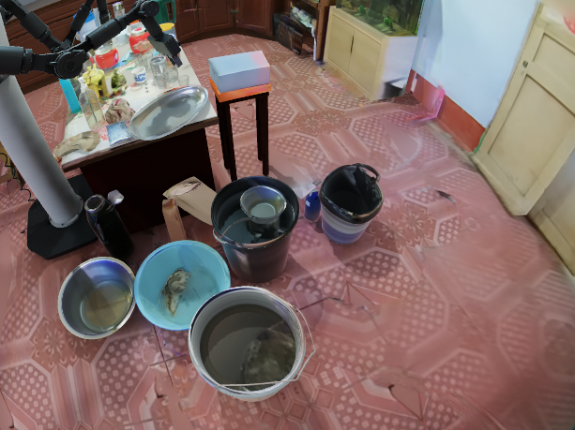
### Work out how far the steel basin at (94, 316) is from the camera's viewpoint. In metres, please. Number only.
1.19

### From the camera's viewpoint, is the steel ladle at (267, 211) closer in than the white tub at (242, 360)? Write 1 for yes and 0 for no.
0

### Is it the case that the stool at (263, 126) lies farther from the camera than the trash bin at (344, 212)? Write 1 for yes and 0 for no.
1

